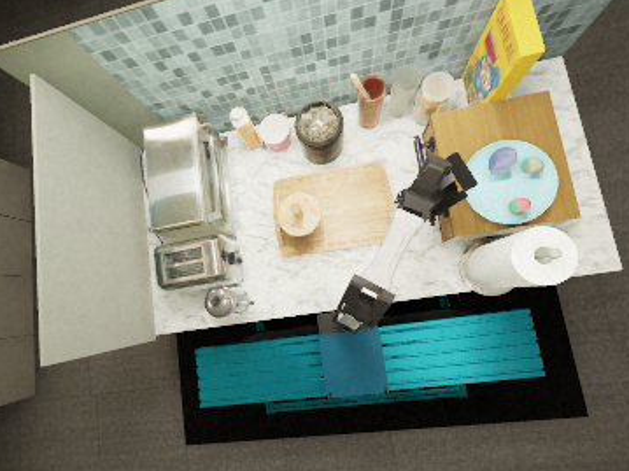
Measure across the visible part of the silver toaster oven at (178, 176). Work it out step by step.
Real size ≈ 27.9 cm
Edges: (147, 180), (229, 172)
Size in pixels = √((229 - 147)² + (180 - 172)²) = 82 px
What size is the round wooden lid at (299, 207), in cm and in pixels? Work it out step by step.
Real size ≈ 14.3 cm
Edges: (299, 193), (299, 235)
Size in pixels = 235 - 193 = 42 px
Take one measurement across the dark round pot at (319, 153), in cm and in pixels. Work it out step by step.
Real size ≈ 15.3 cm
Edges: (296, 134), (343, 130)
Size in pixels = √((343 - 296)² + (134 - 130)²) = 47 px
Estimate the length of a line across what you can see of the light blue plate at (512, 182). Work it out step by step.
Real size ≈ 25.1 cm
Edges: (512, 140), (512, 224)
Size in pixels = 224 - 140 = 84 px
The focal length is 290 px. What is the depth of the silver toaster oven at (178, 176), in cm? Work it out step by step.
Depth = focal length · real size / size in pixels = 290 · 27.9 / 82 = 98.7 cm
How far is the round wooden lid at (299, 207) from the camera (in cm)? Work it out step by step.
Depth = focal length · real size / size in pixels = 290 · 14.3 / 42 = 98.7 cm
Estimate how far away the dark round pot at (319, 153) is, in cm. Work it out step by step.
Depth = focal length · real size / size in pixels = 290 · 15.3 / 47 = 94.4 cm
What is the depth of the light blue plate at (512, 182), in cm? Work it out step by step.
Depth = focal length · real size / size in pixels = 290 · 25.1 / 84 = 86.7 cm
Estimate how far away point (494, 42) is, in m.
0.817
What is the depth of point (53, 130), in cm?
84.2
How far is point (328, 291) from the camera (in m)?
1.033
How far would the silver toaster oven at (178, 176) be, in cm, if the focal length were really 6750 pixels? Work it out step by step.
Depth = focal length · real size / size in pixels = 6750 · 27.9 / 82 = 2296.6 cm
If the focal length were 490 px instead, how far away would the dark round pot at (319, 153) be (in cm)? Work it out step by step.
Depth = focal length · real size / size in pixels = 490 · 15.3 / 47 = 159.5 cm
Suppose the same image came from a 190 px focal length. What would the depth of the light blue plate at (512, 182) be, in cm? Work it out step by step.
Depth = focal length · real size / size in pixels = 190 · 25.1 / 84 = 56.8 cm
